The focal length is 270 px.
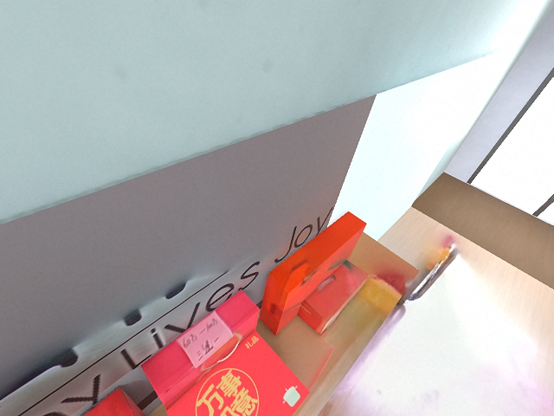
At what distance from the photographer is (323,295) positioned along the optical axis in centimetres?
116.3

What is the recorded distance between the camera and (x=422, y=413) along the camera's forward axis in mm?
1588

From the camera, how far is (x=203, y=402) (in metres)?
0.732

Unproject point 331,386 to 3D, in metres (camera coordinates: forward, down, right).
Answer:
(1.012, 0.674, 0.207)

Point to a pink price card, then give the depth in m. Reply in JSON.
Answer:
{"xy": [204, 341], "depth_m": 0.724}

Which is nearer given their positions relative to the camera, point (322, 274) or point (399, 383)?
point (322, 274)

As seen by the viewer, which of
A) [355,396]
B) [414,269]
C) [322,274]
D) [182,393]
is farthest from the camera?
[355,396]

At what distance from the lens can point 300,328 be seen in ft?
3.809

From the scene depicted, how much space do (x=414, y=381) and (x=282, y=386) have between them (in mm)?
1393

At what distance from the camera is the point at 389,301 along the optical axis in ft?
4.312

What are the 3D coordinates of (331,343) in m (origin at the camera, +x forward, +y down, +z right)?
(1.129, 0.570, 0.228)

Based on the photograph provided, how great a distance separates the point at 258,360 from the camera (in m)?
0.824

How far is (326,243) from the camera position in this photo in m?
1.072

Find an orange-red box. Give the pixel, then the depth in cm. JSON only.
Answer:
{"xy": [309, 257], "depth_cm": 101.0}

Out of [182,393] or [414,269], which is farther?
[414,269]

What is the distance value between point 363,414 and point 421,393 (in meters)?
0.419

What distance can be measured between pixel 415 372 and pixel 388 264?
0.856 m

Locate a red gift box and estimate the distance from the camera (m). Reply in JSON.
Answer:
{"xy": [168, 379], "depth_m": 0.651}

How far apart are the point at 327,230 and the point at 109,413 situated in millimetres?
868

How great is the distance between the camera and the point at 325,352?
110.1 cm
